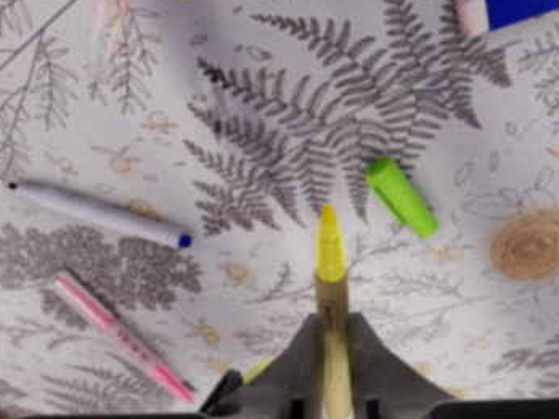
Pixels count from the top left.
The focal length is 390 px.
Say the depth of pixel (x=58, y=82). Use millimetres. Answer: 174 mm
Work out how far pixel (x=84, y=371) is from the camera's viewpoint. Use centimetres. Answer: 31.3 cm
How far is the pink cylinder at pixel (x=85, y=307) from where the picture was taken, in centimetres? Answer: 24.8 cm
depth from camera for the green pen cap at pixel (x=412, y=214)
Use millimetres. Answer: 162 mm
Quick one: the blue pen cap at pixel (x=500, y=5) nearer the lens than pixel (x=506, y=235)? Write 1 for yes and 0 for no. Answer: 1
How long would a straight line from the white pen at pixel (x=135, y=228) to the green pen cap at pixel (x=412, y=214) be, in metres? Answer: 0.133 m
